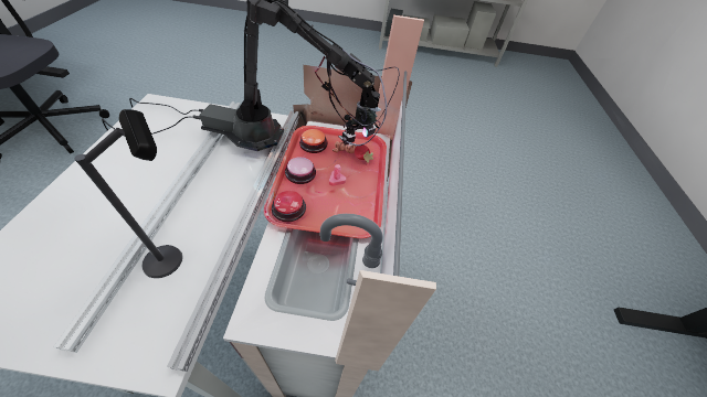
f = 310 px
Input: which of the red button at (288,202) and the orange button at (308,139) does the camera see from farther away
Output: orange button
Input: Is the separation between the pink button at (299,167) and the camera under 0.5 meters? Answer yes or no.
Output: no
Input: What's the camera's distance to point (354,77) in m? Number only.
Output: 0.73
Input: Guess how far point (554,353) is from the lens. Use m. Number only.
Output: 1.35
